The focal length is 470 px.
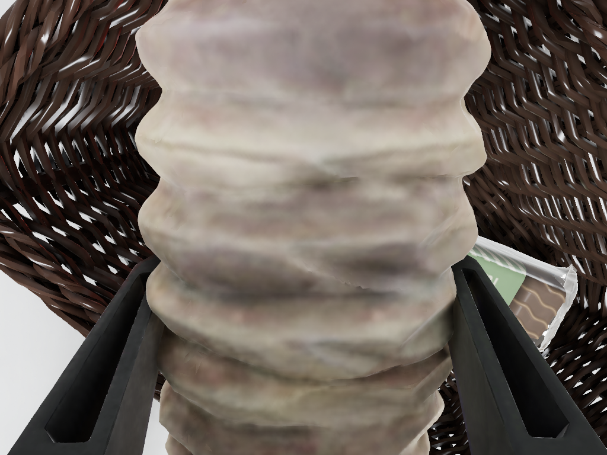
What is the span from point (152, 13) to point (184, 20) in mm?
91

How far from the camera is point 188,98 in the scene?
8.8 centimetres

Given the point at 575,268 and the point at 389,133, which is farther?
the point at 575,268

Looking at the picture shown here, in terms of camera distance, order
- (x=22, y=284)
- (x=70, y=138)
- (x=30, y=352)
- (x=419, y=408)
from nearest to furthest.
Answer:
(x=419, y=408) < (x=22, y=284) < (x=70, y=138) < (x=30, y=352)

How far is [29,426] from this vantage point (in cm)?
7.9

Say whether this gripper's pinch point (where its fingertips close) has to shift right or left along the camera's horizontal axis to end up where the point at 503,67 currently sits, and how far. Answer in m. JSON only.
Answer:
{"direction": "right", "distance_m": 0.073}

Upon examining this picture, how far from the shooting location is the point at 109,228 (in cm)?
18.3

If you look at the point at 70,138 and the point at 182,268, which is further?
the point at 70,138

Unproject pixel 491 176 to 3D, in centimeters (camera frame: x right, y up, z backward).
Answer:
(9.6, 2.6, -24.1)

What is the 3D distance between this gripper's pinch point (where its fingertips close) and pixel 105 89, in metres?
0.12

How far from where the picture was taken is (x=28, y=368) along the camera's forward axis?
28.9 cm

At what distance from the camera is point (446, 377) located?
0.11 metres

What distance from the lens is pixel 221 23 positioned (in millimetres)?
79

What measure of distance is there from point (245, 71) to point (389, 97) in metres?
0.03

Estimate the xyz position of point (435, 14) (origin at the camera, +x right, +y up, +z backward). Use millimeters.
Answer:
(23, 38, -84)

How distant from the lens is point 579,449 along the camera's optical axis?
0.253 feet

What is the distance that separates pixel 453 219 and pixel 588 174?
4.99 inches

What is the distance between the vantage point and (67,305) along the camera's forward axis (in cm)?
15.8

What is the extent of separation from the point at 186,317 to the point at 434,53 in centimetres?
6.9

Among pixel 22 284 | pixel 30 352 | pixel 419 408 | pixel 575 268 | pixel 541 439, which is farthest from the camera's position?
pixel 30 352

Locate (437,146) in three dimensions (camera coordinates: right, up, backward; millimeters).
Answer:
(25, 15, -87)

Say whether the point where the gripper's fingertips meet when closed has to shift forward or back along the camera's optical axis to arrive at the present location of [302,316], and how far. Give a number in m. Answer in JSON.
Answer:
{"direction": "back", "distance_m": 0.032}

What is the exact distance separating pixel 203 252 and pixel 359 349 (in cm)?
3.6

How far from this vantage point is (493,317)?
105 millimetres

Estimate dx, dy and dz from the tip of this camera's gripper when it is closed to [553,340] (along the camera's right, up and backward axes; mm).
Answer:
(136, -54, -136)

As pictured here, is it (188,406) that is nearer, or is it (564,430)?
(564,430)

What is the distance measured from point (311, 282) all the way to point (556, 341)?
223mm
